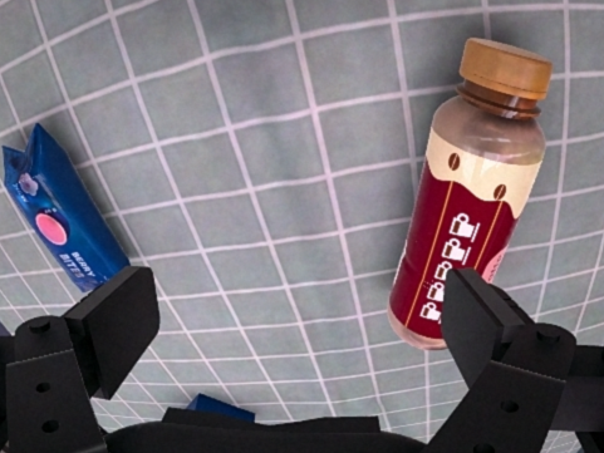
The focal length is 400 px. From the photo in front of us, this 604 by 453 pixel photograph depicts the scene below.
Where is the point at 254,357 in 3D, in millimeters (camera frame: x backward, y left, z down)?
(-316, 40, 107)

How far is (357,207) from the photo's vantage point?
0.747ft

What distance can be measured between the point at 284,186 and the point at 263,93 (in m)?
0.053

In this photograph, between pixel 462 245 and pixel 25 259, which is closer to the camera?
pixel 462 245

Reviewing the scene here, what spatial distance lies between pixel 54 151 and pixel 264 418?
31.9 cm

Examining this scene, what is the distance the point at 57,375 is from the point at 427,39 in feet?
0.627

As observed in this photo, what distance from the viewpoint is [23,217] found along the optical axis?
251 millimetres

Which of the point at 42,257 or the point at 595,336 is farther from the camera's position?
the point at 595,336

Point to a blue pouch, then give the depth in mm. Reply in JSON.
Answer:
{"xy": [45, 181], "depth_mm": 192}

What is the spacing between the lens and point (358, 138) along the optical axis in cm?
20.4

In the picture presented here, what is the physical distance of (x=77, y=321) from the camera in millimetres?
77

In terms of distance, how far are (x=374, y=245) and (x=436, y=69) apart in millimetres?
111

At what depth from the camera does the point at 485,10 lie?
6.26 inches

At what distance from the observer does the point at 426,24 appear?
6.56 inches

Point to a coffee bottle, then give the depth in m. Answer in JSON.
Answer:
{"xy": [474, 200], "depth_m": 0.161}

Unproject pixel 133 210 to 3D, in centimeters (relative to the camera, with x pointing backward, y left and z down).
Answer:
(-23.9, 10.7, -1.0)

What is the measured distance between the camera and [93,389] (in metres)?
0.078

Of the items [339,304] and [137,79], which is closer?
[137,79]

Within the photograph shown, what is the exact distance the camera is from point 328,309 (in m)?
0.275
